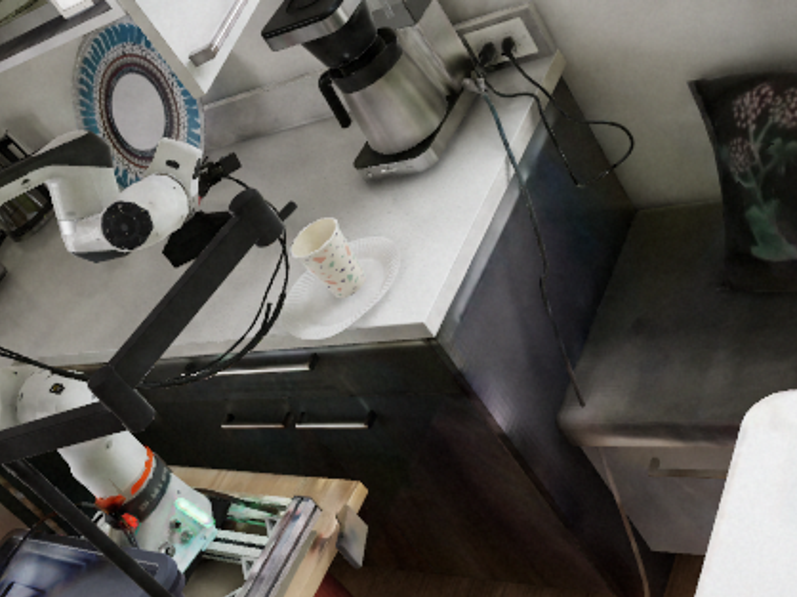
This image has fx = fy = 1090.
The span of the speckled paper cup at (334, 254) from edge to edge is 0.07 m.
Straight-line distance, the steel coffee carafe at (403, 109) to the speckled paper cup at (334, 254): 0.32 m.
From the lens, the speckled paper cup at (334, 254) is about 1.71 m away.
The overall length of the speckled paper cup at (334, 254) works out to 0.13 m.
